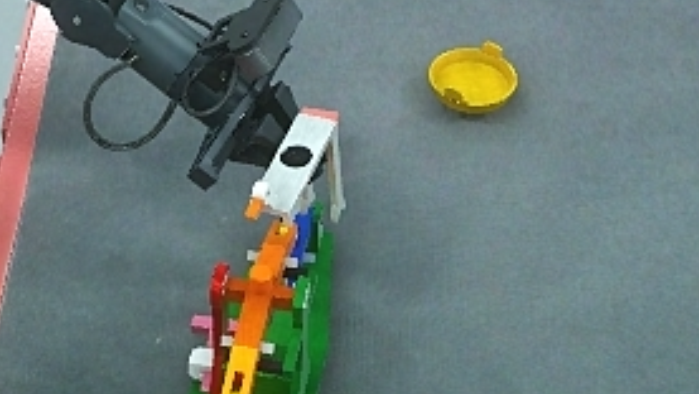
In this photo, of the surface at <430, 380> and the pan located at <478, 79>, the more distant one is the pan located at <478, 79>.
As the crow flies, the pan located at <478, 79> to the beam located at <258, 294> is 0.48 m.
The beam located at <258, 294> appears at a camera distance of 1.23 m.
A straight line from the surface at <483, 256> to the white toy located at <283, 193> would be 0.30 m long.
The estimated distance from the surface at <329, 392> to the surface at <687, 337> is 0.32 m.
